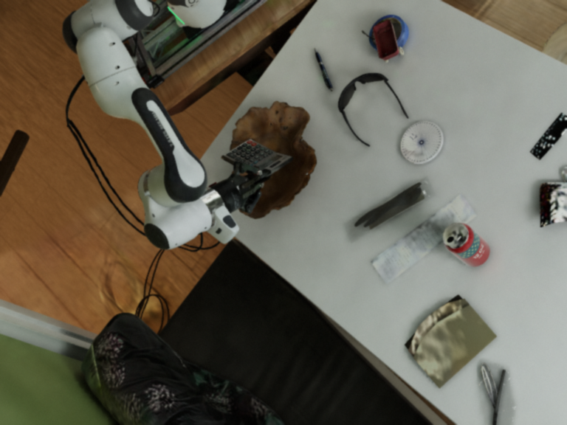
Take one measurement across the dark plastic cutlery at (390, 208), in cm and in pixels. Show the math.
Physical size ≈ 22.6 cm
Edges: (347, 233), (431, 185)
Size in pixels = √((431 - 347)² + (233 - 185)²) = 97 px
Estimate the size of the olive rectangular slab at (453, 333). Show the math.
Physical size ≈ 16.4 cm
Edges: (419, 365), (477, 313)
Size in pixels = √((477 - 419)² + (365 - 313)²) = 78 px
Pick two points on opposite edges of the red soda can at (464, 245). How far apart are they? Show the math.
Physical size ≈ 6.4 cm
Edges: (456, 256), (476, 232)
Size in pixels = √((476 - 456)² + (256 - 232)²) = 31 px
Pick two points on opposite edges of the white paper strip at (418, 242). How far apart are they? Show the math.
Physical size ≈ 25.1 cm
Edges: (378, 273), (469, 205)
Size in pixels = √((469 - 378)² + (273 - 205)²) = 114 px
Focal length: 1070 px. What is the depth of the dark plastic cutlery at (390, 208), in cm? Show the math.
Depth = focal length × physical size / size in pixels = 1070 × 22.6 / 97 = 249.3 cm
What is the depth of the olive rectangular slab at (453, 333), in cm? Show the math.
Depth = focal length × physical size / size in pixels = 1070 × 16.4 / 78 = 225.0 cm
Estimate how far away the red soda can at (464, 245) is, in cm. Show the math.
Depth = focal length × physical size / size in pixels = 1070 × 6.4 / 31 = 220.9 cm
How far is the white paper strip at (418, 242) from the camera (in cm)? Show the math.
Depth = focal length × physical size / size in pixels = 1070 × 25.1 / 114 = 235.6 cm
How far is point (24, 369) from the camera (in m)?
2.57
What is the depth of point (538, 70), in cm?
235.8
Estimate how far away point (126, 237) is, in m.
3.77
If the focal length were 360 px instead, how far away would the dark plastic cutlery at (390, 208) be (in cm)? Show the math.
Depth = focal length × physical size / size in pixels = 360 × 22.6 / 97 = 83.9 cm
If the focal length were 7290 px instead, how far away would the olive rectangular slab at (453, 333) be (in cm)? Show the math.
Depth = focal length × physical size / size in pixels = 7290 × 16.4 / 78 = 1532.8 cm
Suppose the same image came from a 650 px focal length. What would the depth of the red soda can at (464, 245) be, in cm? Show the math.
Depth = focal length × physical size / size in pixels = 650 × 6.4 / 31 = 134.2 cm
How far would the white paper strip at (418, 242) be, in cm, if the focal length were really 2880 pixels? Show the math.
Depth = focal length × physical size / size in pixels = 2880 × 25.1 / 114 = 634.1 cm
